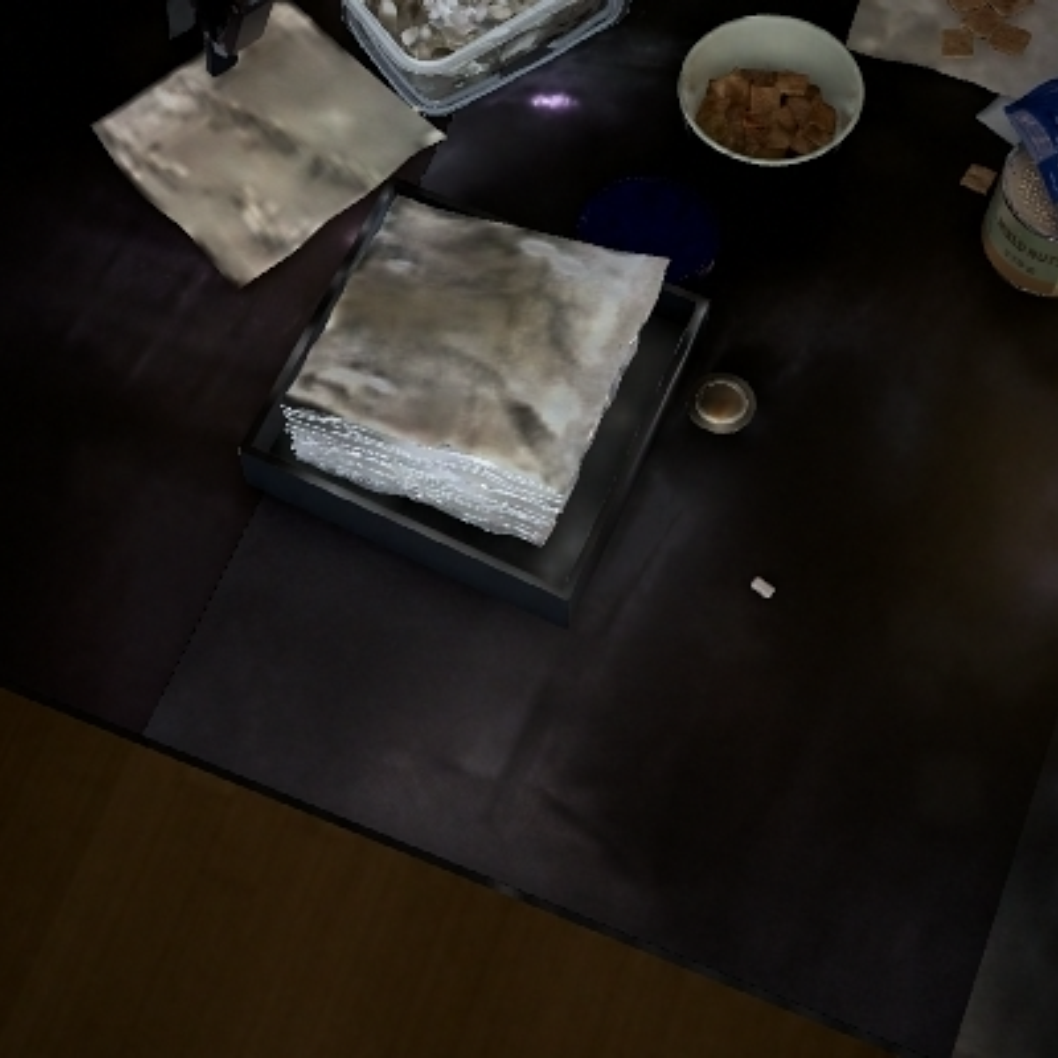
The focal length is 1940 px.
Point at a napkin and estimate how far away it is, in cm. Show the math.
Pixel: (247, 136)
Endpoints: (162, 211), (359, 62)
Apparent size = √((359 - 162)² + (211 - 62)²) = 247 px
True size ≈ 17.2 cm
Depth = focal length · true size / apparent size = 1940 · 17.2 / 247 = 135.1 cm
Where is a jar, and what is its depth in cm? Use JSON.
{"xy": [1022, 234], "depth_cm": 117.3}
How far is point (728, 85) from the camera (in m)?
1.247
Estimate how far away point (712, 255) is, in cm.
122.7
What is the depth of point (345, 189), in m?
1.275
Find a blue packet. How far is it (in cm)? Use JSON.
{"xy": [1048, 107], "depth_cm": 118.6}
